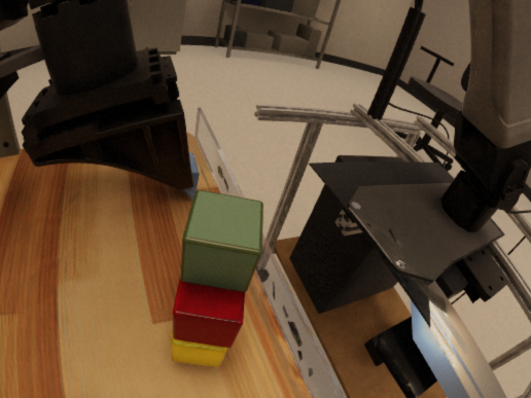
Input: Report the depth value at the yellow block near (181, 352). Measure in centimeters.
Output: roughly 14.3 cm
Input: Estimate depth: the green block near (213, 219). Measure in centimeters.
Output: roughly 11.4 cm
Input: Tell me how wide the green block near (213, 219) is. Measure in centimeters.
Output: roughly 2.9 cm
